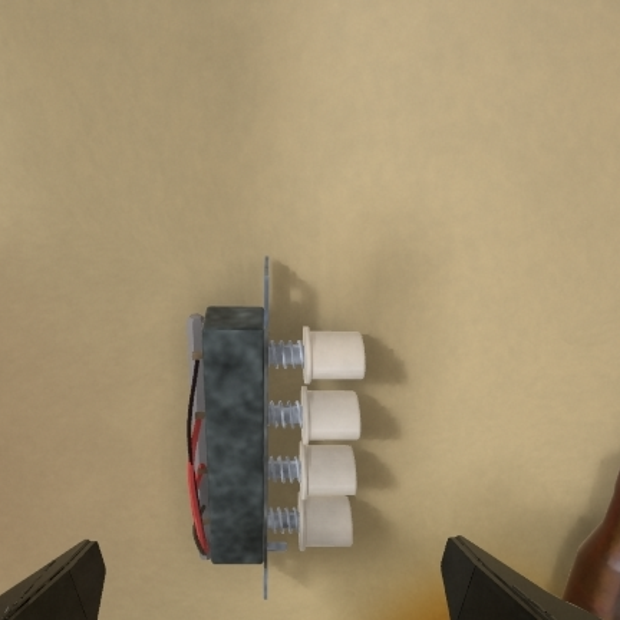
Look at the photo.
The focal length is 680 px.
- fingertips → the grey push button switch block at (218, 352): 4.4 cm
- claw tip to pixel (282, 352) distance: 4.5 cm
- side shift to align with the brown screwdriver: right: 9.4 cm
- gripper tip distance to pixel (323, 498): 5.9 cm
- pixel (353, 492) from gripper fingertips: 4.5 cm
